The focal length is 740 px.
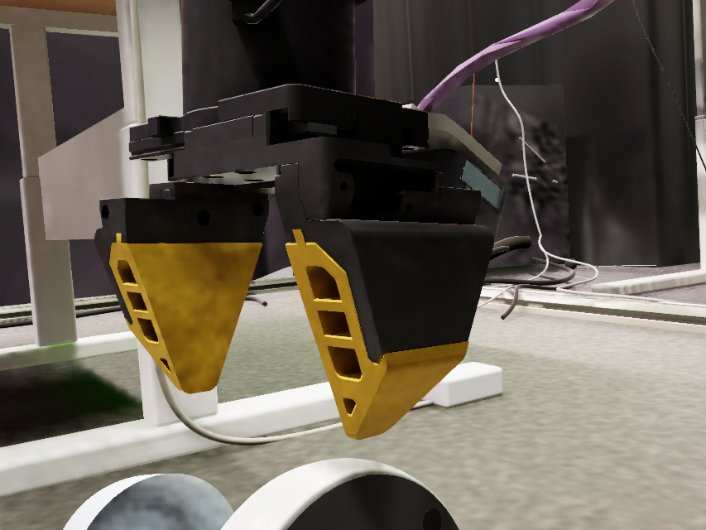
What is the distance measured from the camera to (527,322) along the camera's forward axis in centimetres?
128.4

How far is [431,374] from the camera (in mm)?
209

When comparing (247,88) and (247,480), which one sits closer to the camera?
(247,88)

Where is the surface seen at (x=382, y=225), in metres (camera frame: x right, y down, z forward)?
(0.008, -0.010, 0.189)

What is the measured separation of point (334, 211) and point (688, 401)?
2.155 feet

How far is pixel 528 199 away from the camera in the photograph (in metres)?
2.160

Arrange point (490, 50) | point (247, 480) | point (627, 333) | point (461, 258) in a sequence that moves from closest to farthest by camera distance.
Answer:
1. point (461, 258)
2. point (490, 50)
3. point (247, 480)
4. point (627, 333)

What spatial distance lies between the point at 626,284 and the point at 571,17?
133.8 cm

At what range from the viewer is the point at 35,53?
1185mm

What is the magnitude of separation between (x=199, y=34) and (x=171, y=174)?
0.219ft

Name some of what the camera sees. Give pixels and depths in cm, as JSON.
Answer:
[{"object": "power cord", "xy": [257, 441], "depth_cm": 68.3}]

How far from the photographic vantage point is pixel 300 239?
19.4 cm

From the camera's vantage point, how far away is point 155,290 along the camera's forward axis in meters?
0.270

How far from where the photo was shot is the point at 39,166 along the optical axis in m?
1.184

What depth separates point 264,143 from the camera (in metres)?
0.197

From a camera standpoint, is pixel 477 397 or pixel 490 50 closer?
pixel 490 50

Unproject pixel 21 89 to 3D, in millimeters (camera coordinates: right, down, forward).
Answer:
(-517, -274, 1175)

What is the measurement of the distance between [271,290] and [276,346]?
91.1cm
